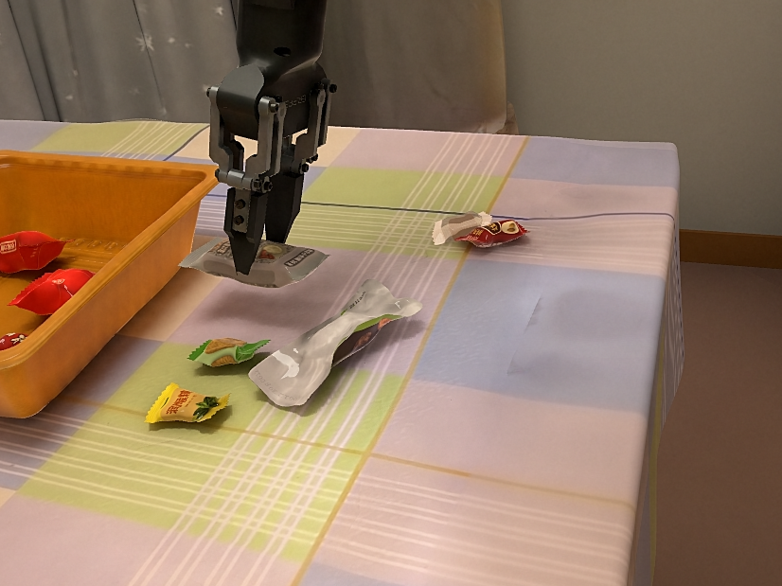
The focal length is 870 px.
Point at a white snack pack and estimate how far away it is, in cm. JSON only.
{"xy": [310, 350], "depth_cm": 50.0}
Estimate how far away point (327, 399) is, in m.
0.48
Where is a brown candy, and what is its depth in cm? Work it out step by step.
Position in the image: (443, 230)
Edge pixels: (432, 234), (492, 218)
Apparent size = sqrt((492 - 432)^2 + (234 - 218)^2) = 62 px
Real size ≈ 4.5 cm
Distance from the camera = focal length * real size / apparent size = 870 * 4.5 / 62 = 63.1 cm
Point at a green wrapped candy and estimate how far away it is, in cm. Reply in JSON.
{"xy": [230, 350], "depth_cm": 51.2}
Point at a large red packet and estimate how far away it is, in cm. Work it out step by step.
Position in the image: (33, 254)
Edge pixels: (20, 232), (25, 269)
Apparent size = sqrt((25 - 20)^2 + (269 - 232)^2) = 37 px
Real size ≈ 2.8 cm
Distance from the camera = focal length * real size / apparent size = 870 * 2.8 / 37 = 65.8 cm
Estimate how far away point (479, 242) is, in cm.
61.1
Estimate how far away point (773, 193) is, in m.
1.92
